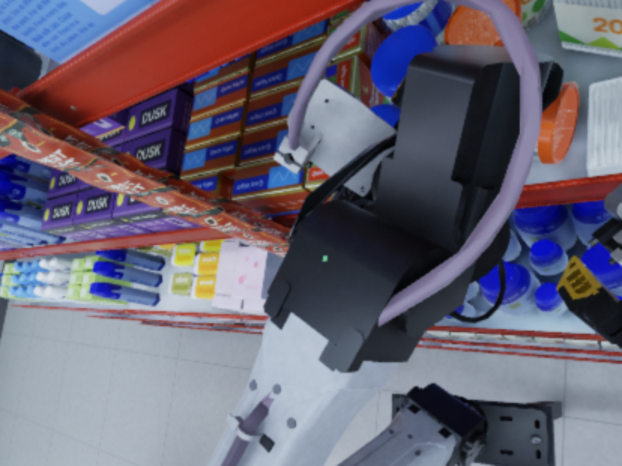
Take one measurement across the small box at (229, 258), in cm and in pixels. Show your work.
True span ≈ 11.4 cm
Edge pixels: (217, 293), (236, 240)
Span in the image = √((236 - 217)² + (293 - 240)²) = 56 px
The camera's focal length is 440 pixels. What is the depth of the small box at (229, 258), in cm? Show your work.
Depth = focal length · true span / span in the image = 440 · 11.4 / 56 = 89.6 cm
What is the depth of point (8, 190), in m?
0.849
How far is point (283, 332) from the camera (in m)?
0.228
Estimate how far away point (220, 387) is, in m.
2.136
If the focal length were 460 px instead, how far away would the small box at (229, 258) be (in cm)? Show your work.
Depth = focal length · true span / span in the image = 460 · 11.4 / 56 = 93.6 cm
